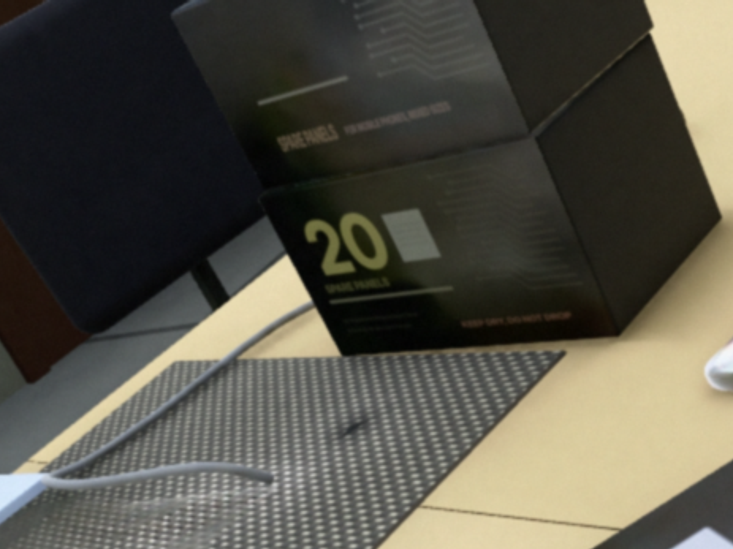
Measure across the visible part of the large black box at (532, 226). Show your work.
Actual size ≈ 20.5 cm
Edge pixels: (320, 313), (699, 158)
Apparent size = √((699 - 320)² + (313 - 158)²) = 409 px
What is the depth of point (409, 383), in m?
0.640
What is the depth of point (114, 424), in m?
0.788
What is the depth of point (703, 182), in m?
0.626
